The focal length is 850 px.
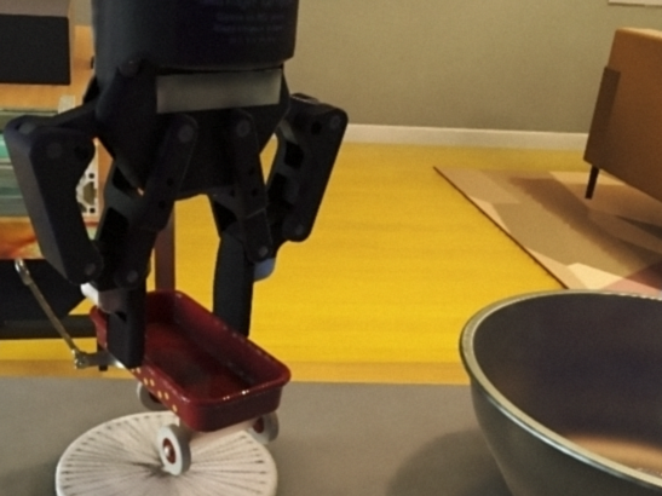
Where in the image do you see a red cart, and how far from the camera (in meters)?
(207,369), 0.364 meters

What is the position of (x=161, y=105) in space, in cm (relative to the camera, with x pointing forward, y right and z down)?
(29.9, -6.0, -5.0)

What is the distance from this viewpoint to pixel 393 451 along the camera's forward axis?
439 mm

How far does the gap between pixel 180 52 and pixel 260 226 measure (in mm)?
92

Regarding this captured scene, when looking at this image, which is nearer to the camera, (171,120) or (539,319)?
(171,120)

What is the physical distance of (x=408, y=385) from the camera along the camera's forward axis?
1.672 feet

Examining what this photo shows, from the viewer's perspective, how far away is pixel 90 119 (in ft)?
0.957

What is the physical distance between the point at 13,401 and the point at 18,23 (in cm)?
80.2

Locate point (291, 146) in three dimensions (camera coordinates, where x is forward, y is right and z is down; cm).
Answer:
(37.0, -1.8, -4.3)

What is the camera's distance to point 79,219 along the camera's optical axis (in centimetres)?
29.2

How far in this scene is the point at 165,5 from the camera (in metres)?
0.274

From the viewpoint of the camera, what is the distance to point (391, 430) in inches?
18.09

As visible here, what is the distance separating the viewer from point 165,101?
0.300 meters

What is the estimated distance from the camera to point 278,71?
328 mm

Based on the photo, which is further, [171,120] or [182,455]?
[182,455]

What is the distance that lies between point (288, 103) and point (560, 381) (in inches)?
9.05

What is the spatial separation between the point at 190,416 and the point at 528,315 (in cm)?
21.2

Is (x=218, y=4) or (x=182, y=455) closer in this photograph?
(x=218, y=4)
